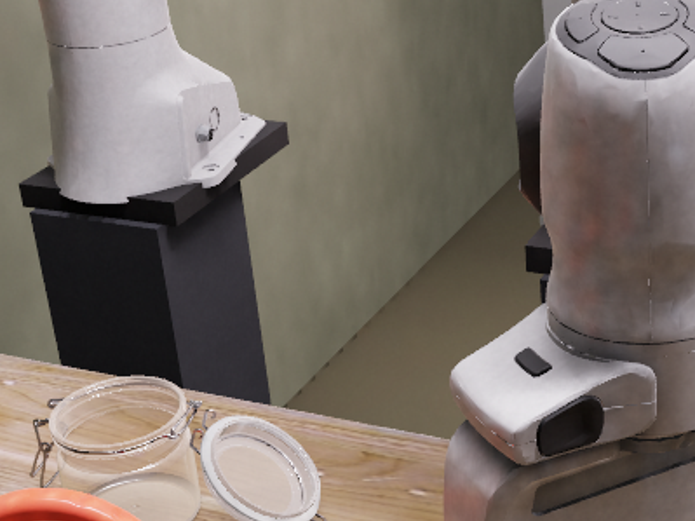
**Question:** How far away from the viewer does the clear jar at x=133, y=436 sit?
**Answer:** about 0.95m

**Question:** From the camera's viewpoint, is the spot at pixel x=344, y=6 closer in than the spot at pixel x=586, y=274? Return a boolean.
**Answer:** false

**Question:** Distance from camera to the spot at pixel x=258, y=86 minus distance to the spot at pixel x=35, y=190: what is it?
**Answer:** about 1.14m

**Question:** Between the clear jar at x=133, y=436 and the spot at pixel x=469, y=387, how far is it?
**Answer:** about 0.36m

